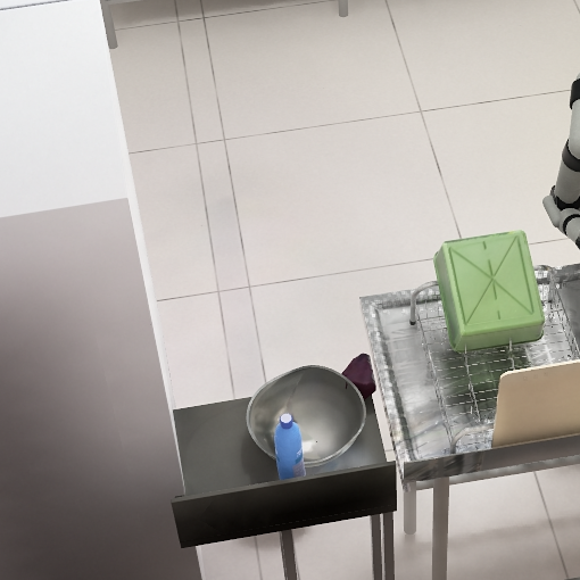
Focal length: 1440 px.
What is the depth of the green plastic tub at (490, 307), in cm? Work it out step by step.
True size: about 27.1 cm
Opposite edges: (478, 235), (500, 346)
Size in the image = sqrt((500 - 478)^2 + (346 - 235)^2) = 113 px
Depth = focal length * true size / size in the image = 1440 * 27.1 / 113 = 345.3 cm
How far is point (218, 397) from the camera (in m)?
4.59
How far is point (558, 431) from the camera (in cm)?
324.0
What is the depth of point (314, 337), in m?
4.74
